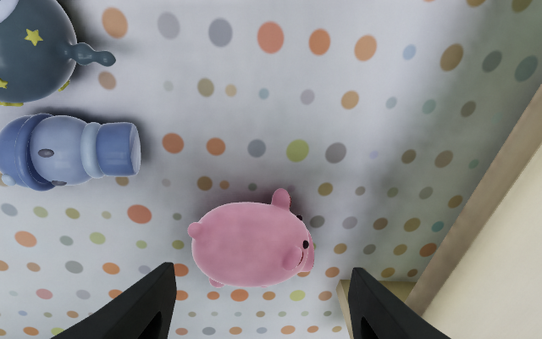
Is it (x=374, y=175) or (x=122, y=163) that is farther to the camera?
(x=374, y=175)

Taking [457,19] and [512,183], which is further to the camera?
[457,19]

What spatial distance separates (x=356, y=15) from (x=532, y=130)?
0.184 ft

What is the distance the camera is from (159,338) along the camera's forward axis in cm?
9.1

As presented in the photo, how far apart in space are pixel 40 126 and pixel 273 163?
0.247 feet

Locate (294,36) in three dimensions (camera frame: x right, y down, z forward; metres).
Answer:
(0.007, -0.041, 0.098)

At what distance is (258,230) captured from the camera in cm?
11.0

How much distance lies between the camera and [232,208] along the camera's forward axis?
11.5 cm

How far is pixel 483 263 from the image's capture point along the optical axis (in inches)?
3.38

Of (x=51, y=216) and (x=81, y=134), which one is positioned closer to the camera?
(x=81, y=134)

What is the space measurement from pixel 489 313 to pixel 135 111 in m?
0.132

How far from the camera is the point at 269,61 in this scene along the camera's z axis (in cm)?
10.2

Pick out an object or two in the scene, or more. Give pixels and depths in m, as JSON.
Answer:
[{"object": "small blue gray figurine", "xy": [25, 157], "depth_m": 0.089}, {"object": "pink pig figurine", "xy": [238, 238], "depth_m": 0.108}]

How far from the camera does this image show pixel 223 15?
0.093 m

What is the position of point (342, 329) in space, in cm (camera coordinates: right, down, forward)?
(4.3, 9.7, 19.2)

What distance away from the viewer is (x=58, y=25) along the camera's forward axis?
7.6 cm

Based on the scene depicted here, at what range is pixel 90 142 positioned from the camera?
0.095m

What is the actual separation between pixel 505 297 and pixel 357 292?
0.044 metres
